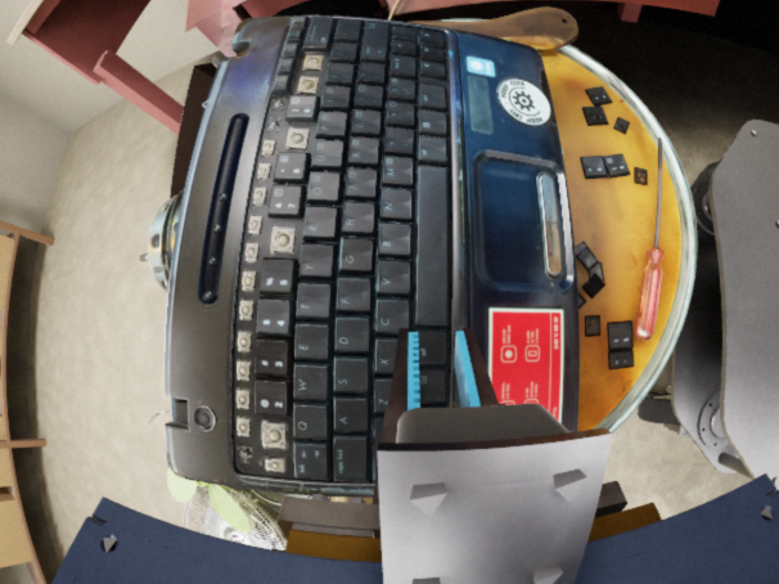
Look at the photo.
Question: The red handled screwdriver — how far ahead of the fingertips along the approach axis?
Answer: 4.4 centimetres.

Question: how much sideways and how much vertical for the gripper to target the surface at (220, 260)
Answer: 10.4 centimetres left, 2.7 centimetres up.

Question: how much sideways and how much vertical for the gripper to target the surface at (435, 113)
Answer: 0.4 centimetres right, 9.3 centimetres up.

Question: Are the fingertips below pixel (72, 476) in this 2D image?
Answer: No.

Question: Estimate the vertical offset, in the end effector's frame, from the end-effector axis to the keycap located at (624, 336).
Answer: 3.0 centimetres down.

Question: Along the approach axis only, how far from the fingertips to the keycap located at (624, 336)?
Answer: 4.4 centimetres.

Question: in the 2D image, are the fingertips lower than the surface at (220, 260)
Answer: Yes.

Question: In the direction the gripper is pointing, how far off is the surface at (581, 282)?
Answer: 7.2 centimetres.

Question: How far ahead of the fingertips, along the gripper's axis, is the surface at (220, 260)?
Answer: 2.9 centimetres.

